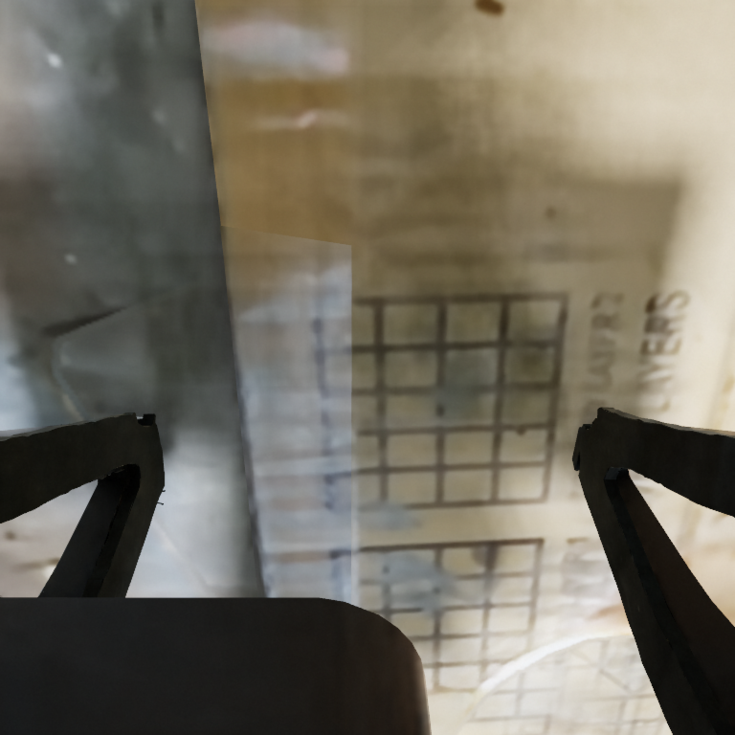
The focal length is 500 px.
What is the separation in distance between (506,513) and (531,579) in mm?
22

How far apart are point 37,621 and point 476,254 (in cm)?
9.3

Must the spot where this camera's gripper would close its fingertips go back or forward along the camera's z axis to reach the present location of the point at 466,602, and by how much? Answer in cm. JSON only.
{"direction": "forward", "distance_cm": 2.5}

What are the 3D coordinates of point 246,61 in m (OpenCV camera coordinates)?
(-0.021, -0.054, 0.089)

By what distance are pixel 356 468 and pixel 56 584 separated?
0.198 feet

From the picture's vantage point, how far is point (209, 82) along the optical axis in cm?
9.0

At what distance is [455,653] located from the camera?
13.7cm

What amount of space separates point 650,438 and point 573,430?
3.7cm

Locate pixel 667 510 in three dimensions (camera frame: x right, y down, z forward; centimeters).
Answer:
(7.4, 3.5, 12.4)

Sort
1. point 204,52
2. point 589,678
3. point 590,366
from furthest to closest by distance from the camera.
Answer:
point 589,678
point 590,366
point 204,52

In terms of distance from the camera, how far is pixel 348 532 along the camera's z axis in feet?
0.401

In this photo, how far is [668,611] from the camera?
3.09 inches

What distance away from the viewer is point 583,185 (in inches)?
3.85

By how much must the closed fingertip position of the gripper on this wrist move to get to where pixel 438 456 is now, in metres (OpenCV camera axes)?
(0.016, 0.005, 0.011)

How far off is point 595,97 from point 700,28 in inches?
0.80

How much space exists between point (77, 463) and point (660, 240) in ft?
0.371

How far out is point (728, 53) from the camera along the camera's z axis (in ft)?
0.299

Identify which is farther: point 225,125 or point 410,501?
point 410,501

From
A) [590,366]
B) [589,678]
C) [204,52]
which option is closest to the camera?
[204,52]

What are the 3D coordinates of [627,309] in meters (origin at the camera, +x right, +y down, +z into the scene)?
(0.055, -0.012, 0.106)

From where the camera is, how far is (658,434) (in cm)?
7.7

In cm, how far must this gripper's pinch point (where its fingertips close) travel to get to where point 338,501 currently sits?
2.2

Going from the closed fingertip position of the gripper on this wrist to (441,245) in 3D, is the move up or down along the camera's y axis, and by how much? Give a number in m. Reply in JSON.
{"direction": "up", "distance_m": 0.040}

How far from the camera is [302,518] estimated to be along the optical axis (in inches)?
4.73

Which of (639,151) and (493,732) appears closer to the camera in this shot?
(639,151)

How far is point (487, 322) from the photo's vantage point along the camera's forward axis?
0.349ft
